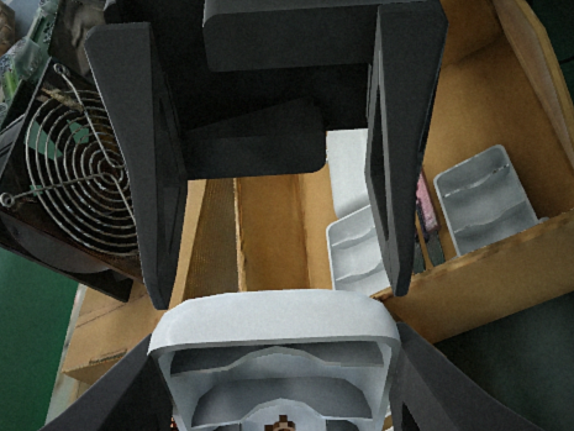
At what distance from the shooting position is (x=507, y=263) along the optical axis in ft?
0.823

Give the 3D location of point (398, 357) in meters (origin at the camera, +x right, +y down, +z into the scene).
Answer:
(0.019, 0.024, 0.103)

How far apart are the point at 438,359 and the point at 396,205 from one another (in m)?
0.064

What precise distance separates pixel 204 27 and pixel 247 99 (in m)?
0.050

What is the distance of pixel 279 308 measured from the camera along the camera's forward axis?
0.101 m

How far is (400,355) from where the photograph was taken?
10.1cm

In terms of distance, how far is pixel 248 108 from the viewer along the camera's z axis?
227 mm

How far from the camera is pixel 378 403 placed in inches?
4.74

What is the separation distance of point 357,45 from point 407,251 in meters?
0.072

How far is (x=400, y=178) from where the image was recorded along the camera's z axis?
15.3cm

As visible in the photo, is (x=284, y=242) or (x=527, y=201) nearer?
(x=527, y=201)

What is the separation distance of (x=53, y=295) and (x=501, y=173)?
0.452 meters

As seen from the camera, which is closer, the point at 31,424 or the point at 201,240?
the point at 201,240

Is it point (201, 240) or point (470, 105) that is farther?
point (201, 240)

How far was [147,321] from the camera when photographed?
1.274 feet

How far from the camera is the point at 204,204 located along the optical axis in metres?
0.421

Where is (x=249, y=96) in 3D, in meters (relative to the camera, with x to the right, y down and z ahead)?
(-0.014, -0.044, 0.223)
